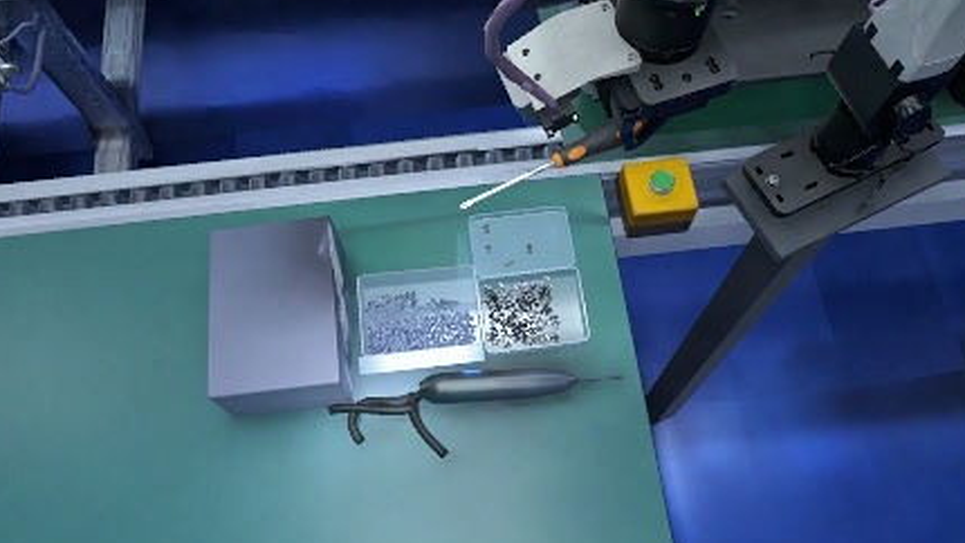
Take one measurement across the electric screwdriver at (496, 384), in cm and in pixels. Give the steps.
Physical span ≈ 21.8 cm
Opposite edges: (419, 389), (623, 376)
Span in pixels = √((623 - 419)² + (389 - 376)²) = 204 px
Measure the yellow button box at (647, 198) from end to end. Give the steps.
Physical span ≈ 9.1 cm
Opposite edges: (617, 202), (695, 192)
Span in pixels = √((695 - 617)² + (202 - 192)²) = 79 px
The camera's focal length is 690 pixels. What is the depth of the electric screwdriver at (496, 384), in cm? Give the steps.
Distance = focal length · physical span / span in pixels = 690 · 21.8 / 204 = 73.7 cm
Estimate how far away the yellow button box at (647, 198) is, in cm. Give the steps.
Distance = focal length · physical span / span in pixels = 690 · 9.1 / 79 = 79.5 cm
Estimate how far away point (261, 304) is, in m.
0.708
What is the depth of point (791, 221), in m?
0.691
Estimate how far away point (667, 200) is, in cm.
80.1
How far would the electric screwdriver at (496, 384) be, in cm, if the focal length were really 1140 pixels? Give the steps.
Distance = focal length · physical span / span in pixels = 1140 · 21.8 / 204 = 121.8 cm
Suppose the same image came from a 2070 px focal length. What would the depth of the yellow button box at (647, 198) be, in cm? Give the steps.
Distance = focal length · physical span / span in pixels = 2070 · 9.1 / 79 = 238.4 cm
